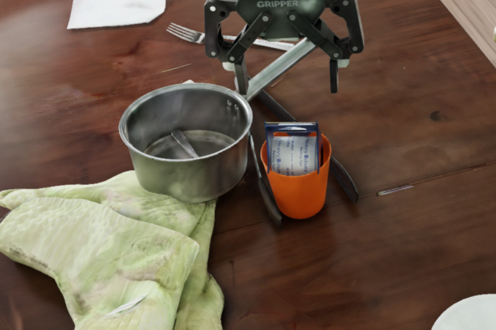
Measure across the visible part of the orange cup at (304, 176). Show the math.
Real size ≈ 6.4 cm
Endpoints: (269, 181), (327, 174)
Apparent size = √((327 − 269)² + (181 − 174)²) = 58 px
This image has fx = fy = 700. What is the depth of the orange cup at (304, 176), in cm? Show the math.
Depth = focal length × real size / apparent size = 700 × 6.4 / 58 = 77.2 cm
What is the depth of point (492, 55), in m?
2.21
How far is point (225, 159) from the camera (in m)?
0.78
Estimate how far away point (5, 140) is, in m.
0.94
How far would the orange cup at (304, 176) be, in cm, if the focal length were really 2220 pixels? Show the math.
Depth = focal length × real size / apparent size = 2220 × 6.4 / 58 = 245.0 cm
